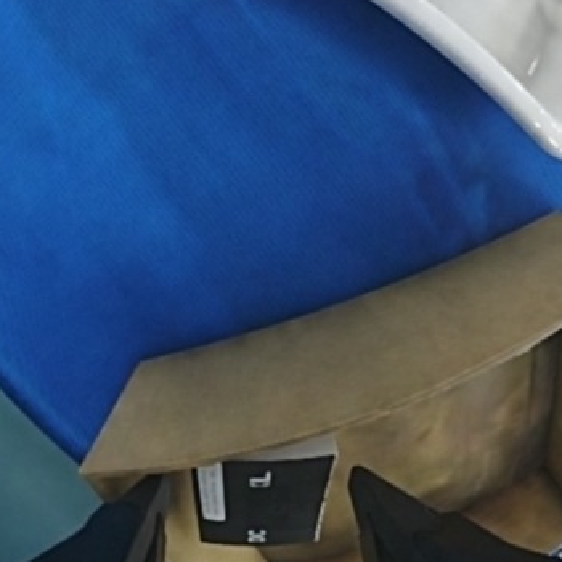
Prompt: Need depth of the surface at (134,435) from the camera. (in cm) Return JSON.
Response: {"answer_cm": 11.4}

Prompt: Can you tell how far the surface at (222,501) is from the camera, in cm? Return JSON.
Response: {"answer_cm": 12.3}

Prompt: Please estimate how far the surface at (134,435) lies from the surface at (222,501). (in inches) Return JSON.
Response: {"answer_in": 1.6}

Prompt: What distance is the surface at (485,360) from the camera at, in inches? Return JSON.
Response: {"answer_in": 3.8}

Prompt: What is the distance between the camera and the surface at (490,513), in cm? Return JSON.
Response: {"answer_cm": 22.0}

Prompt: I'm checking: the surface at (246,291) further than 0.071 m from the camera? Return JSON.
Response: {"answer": true}

